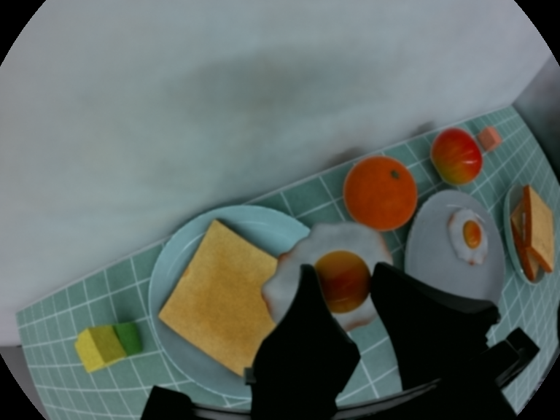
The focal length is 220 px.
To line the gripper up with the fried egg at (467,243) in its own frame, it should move 19.5 cm right and 2.7 cm down.
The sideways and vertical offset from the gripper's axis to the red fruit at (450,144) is 16.2 cm right and 8.6 cm up.
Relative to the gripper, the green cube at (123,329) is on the left.
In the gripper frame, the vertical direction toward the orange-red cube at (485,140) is up.
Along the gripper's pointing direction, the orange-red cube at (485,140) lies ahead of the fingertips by 17.1 cm.
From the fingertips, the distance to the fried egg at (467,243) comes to 20.9 cm.
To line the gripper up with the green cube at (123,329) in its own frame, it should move 19.1 cm left and 9.1 cm down.
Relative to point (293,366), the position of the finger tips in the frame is higher.
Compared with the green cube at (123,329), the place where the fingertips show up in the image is higher.
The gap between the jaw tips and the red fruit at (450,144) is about 20.9 cm.
